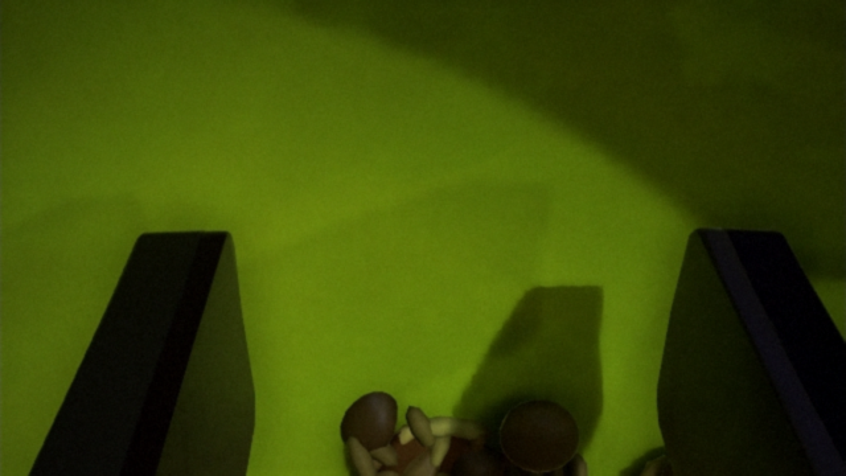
how far till the fingertips are even with the point at [346, 200]
I need it in centimetres. Answer in JSON.
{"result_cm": 1.5}
For this image, determine the depth of the point at [220, 225]. I need it in centimetres. Answer in JSON.
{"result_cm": 8.9}
Tell me how far into the scene the point at [304, 339] sits, measured from the camera. I need it in centimetres. Answer in JSON.
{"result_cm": 9.9}
Is the point at [220, 225] within 1 centimeter of the gripper's line of approach? Answer in JSON.
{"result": false}
left/right distance from the fingertips to the point at [346, 200]
I need it in centimetres. Answer in JSON. Positive means right.
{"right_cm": -1.0}
The point at [304, 339], left or right of the fingertips, and how much, in centimetres? Answer in JSON. Count right as positive.
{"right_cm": -1.6}
